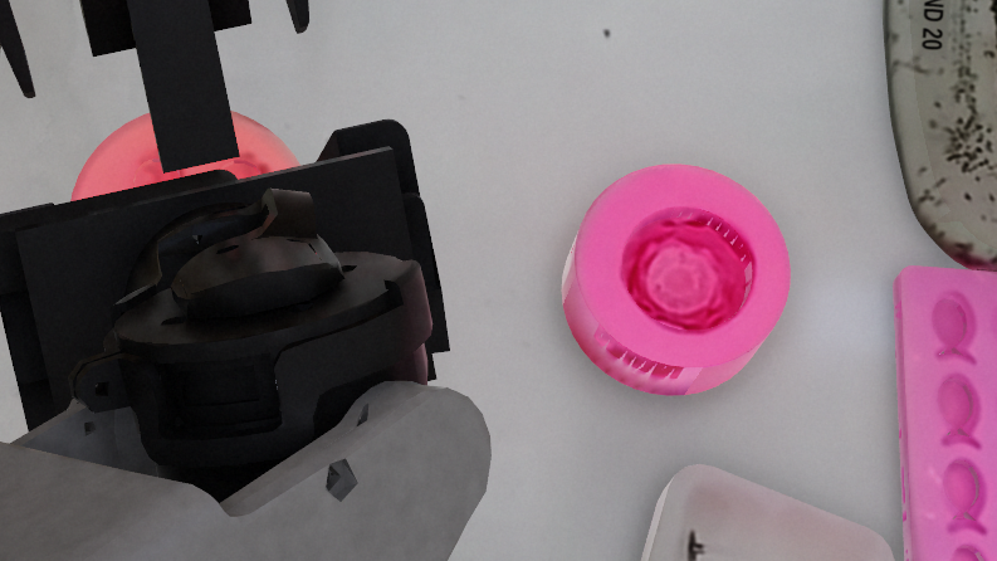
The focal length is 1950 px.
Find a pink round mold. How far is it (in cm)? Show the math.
Location: (658, 243)
Endpoints: (623, 383), (726, 177)
Size in the image = sqrt((726 - 623)^2 + (383 - 177)^2) = 230 px
Actual size ≈ 8.1 cm
Distance = focal length * actual size / size in the image = 1950 * 8.1 / 230 = 68.7 cm
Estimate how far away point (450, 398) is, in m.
0.37
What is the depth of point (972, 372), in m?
0.69
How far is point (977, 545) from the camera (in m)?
0.67
